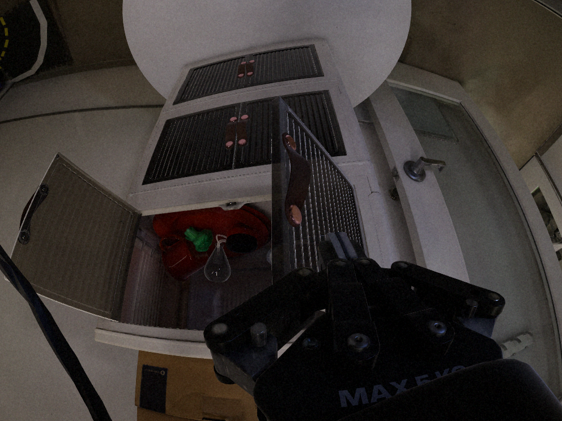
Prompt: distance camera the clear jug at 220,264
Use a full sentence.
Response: Judging by eye, the clear jug at 220,264 is 57.4 cm from the camera.

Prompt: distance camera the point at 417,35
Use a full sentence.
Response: Judging by eye, the point at 417,35 is 122.4 cm from the camera.

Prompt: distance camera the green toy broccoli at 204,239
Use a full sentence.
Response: Judging by eye, the green toy broccoli at 204,239 is 53.1 cm from the camera.

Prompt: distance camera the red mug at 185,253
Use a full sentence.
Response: Judging by eye, the red mug at 185,253 is 52.2 cm from the camera.

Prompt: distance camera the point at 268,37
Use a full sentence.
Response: Judging by eye, the point at 268,37 is 69.1 cm from the camera.

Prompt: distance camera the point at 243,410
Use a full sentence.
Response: Judging by eye, the point at 243,410 is 28.1 cm from the camera.

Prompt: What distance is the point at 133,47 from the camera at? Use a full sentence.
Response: The camera depth at the point at 133,47 is 66.3 cm.

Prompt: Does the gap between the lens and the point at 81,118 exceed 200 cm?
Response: No.

